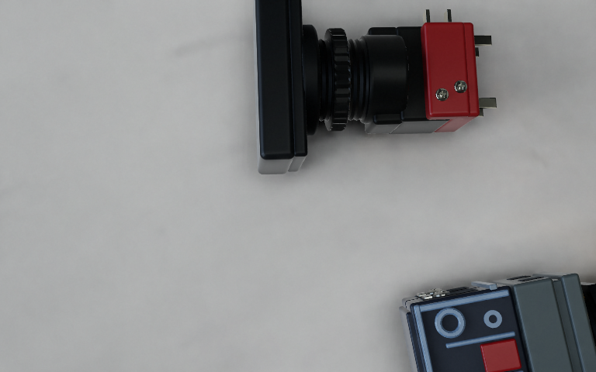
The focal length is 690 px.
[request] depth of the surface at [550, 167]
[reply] 0.198 m.
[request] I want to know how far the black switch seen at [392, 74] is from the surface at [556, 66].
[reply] 0.059 m.
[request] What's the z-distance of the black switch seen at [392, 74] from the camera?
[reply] 0.175 m.
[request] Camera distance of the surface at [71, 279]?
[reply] 0.192 m.
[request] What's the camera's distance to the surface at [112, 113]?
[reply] 0.198 m.
